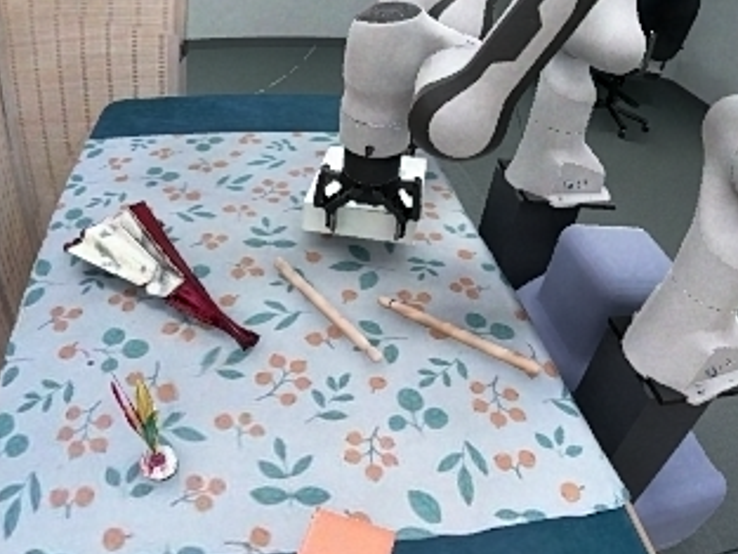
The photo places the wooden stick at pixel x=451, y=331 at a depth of 767 millimetres.
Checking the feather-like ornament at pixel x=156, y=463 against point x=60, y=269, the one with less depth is the feather-like ornament at pixel x=156, y=463.
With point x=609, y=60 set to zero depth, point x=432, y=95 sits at -325 millimetres.
